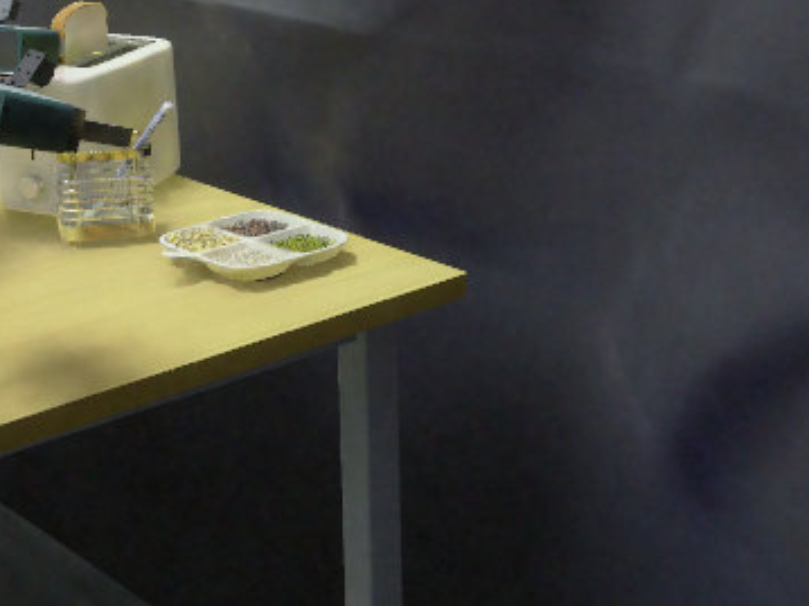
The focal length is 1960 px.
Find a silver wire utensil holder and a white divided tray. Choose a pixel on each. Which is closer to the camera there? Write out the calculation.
Silver wire utensil holder: at (113, 215), depth ≈ 212.2 cm
White divided tray: at (271, 269), depth ≈ 190.9 cm
Depths: 190.9 < 212.2
Closer to the camera: white divided tray
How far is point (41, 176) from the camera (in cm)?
213.1
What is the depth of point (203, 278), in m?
1.94
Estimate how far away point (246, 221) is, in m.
2.07
